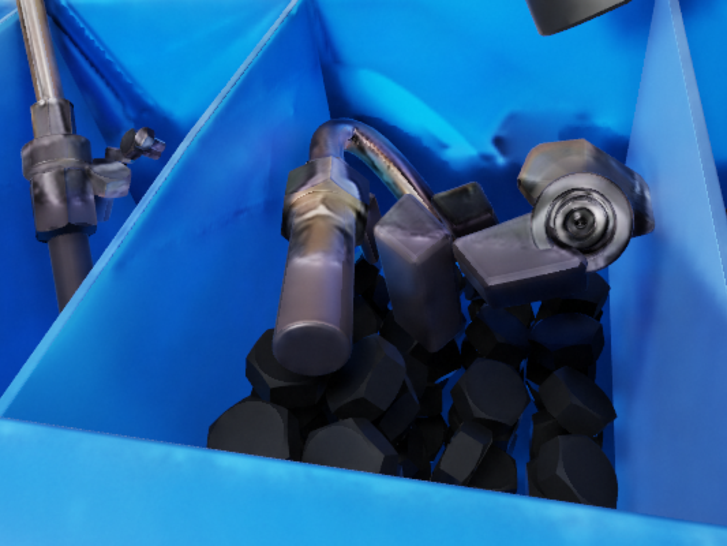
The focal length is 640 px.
The distance from the camera to the dark metal rod seen at [51, 115] is 20.8 cm.
The distance of the metal fitting seen at [512, 268] from the dark metal rod seen at [51, 115] is about 15.5 cm.
Seen from the camera, the metal fitting seen at [512, 268] lies at a depth of 15.1 cm.
The surface at [212, 434] has a depth from the camera of 14.4 cm.
From the camera's viewpoint, the farther of the surface at [465, 432] and the surface at [338, 347] is the surface at [465, 432].
